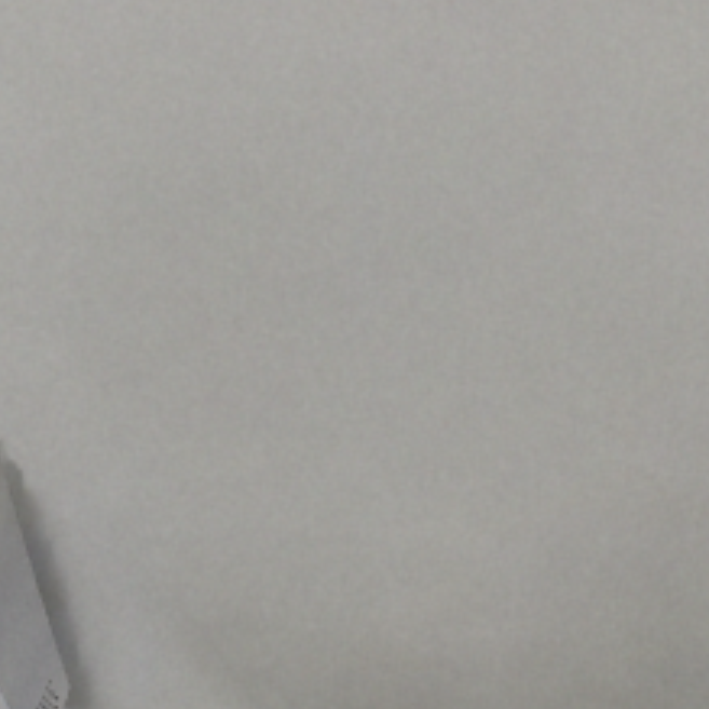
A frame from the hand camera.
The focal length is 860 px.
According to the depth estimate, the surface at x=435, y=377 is 4 in from the camera.
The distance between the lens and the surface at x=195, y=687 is 8 in.
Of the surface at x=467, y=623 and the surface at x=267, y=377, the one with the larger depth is the surface at x=467, y=623.
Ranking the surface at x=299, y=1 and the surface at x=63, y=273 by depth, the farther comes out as the surface at x=63, y=273.
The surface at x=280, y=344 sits 4 in from the camera.
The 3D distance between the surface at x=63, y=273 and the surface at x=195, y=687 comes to 5 in.
